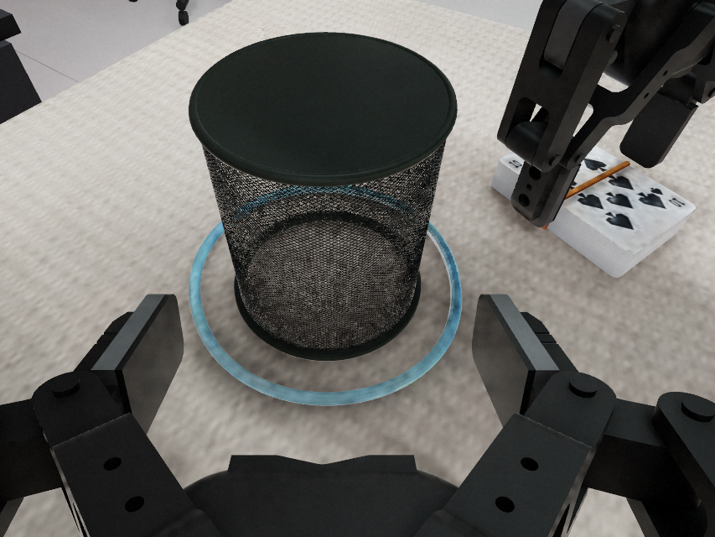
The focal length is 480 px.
Quick one: depth of the light blue ring at pixel column 442, row 248?
[A] 50 millimeters
[B] 239 millimeters
[C] 523 millimeters
[D] 110 millimeters
=> B
How far away does the spot at pixel column 536, row 496 sit from the point where this was shot?
[A] 98 millimeters
[B] 210 millimeters
[C] 144 millimeters
[D] 67 millimeters
=> D
From the camera, how far is the black mesh pen cup at pixel column 334, row 98?
[A] 151 millimeters
[B] 93 millimeters
=> A
How far away does the spot at pixel column 431, row 198 sit from the point where this was shot?
[A] 166 millimeters
[B] 536 millimeters
[C] 298 millimeters
[D] 965 millimeters
=> A
Which object has the greater depth, the spot at pixel column 147, row 306 or the spot at pixel column 638, row 180?
[A] the spot at pixel column 147, row 306
[B] the spot at pixel column 638, row 180
=> B
Where along the depth axis is the spot at pixel column 489, row 300, counting from the camera?
[A] 130 millimeters
[B] 286 millimeters
[C] 193 millimeters
=> A
How far away does the spot at pixel column 539, row 363 sit from the point where this was shot?
[A] 1021 millimeters
[B] 225 millimeters
[C] 105 millimeters
[D] 479 millimeters
=> C
